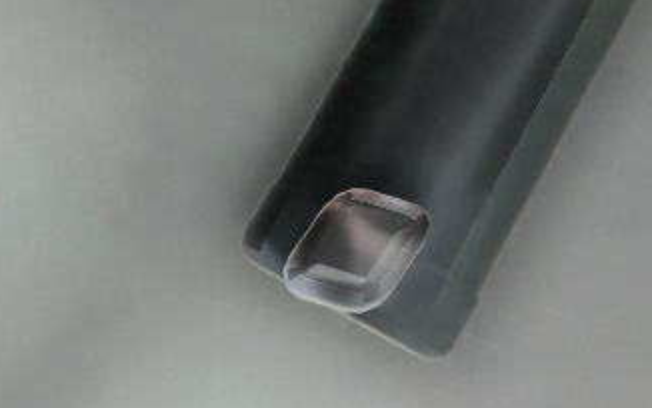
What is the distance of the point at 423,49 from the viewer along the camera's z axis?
0.254m

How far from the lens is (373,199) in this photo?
236 millimetres

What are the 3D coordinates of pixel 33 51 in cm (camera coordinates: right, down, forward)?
(-5.6, -2.9, 30.1)

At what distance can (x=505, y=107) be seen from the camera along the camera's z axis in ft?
0.831

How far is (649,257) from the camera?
0.936ft

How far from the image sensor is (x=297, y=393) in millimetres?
288

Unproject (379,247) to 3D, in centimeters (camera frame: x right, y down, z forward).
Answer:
(0.8, 0.6, 23.4)

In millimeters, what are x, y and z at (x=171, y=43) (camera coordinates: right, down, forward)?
(-29, -30, 299)

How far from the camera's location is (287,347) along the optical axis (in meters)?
0.290

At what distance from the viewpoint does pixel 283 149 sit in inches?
11.58

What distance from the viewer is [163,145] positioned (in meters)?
0.297

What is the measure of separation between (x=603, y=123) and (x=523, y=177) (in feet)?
0.121

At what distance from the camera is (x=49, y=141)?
29.9cm
